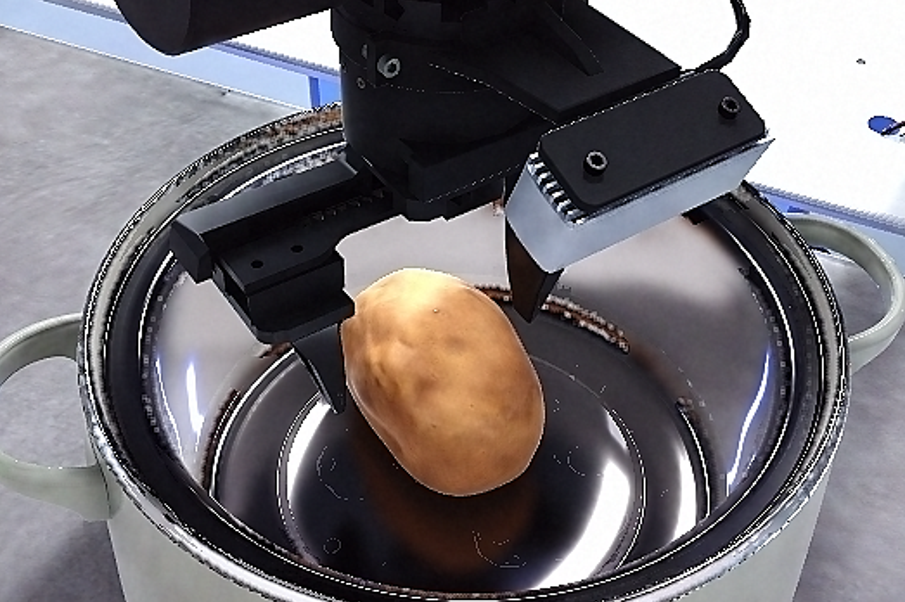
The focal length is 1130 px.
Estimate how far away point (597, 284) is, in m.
0.462
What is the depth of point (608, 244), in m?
0.279
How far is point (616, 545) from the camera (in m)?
0.395
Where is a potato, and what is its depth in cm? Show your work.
Position in the image: (435, 336)
Endpoints: (377, 280), (511, 480)
Size in pixels = √((511 − 377)² + (480 − 280)²) = 241 px
Real size ≈ 8.9 cm
Distance from the camera = focal length × real size ÷ size in pixels = 1130 × 8.9 ÷ 241 = 41.7 cm
